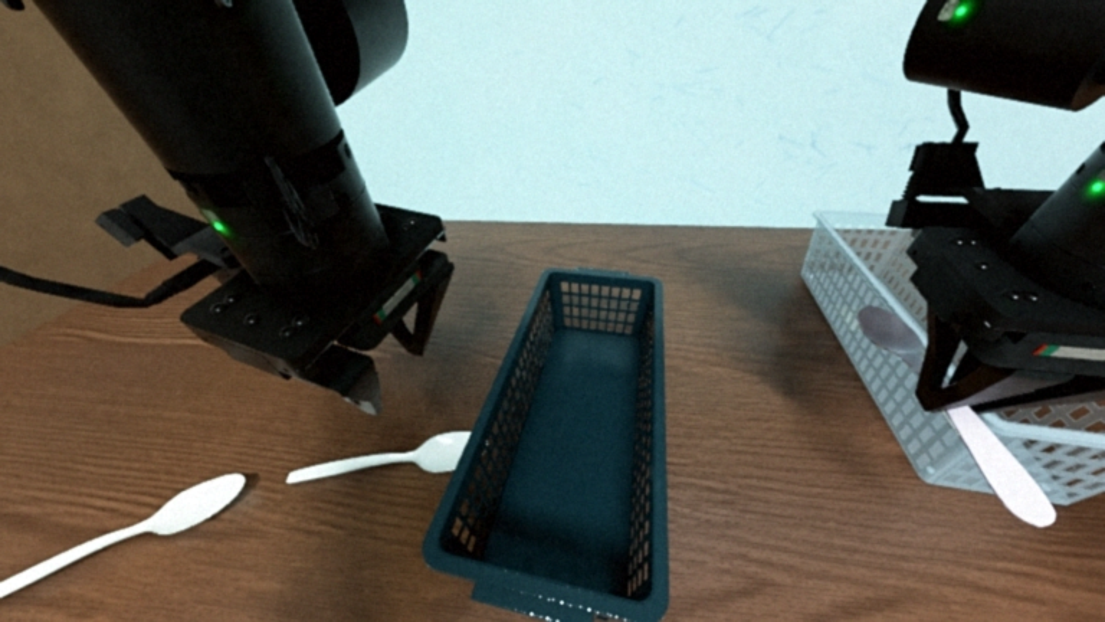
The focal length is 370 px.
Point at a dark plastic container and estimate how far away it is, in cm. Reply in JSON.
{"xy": [567, 550], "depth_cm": 26.2}
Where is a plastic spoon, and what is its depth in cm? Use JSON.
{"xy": [1020, 485], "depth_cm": 17.7}
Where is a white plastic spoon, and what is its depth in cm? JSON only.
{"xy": [194, 498], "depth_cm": 29.5}
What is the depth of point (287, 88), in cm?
11.3
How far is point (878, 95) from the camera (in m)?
0.516
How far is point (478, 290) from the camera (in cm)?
52.0
